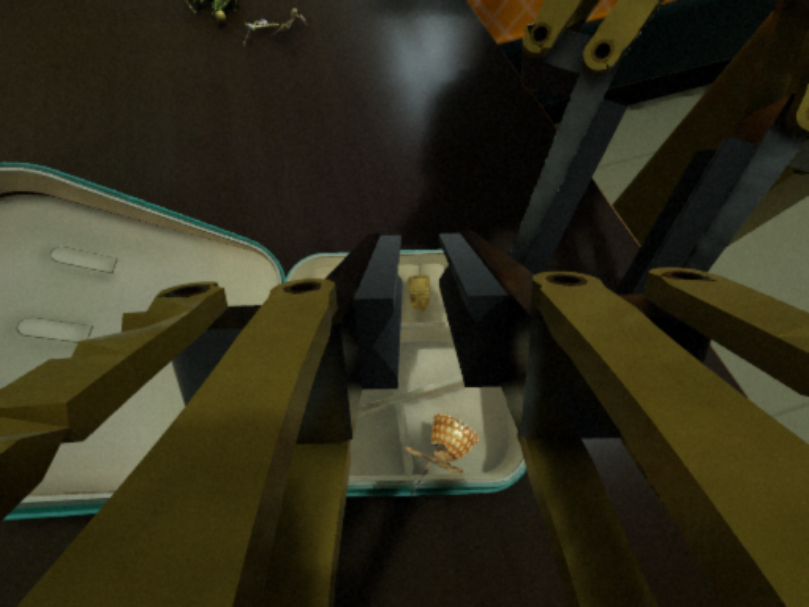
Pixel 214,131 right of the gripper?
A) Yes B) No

B

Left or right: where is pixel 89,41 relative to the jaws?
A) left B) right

A

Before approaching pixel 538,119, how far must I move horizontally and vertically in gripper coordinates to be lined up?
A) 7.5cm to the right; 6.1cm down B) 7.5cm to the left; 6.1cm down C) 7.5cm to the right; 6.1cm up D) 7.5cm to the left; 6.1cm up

C

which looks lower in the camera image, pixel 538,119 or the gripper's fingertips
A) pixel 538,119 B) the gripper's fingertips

B

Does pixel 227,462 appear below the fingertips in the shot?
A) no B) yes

B

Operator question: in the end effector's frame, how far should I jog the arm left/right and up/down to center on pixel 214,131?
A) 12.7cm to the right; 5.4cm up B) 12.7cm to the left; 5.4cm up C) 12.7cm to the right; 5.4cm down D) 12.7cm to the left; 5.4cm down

B

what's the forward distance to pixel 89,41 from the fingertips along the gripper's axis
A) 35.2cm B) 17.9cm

B

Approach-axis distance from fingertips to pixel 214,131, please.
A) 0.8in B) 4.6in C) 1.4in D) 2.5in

B

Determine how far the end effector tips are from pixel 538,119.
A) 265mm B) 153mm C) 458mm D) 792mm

B

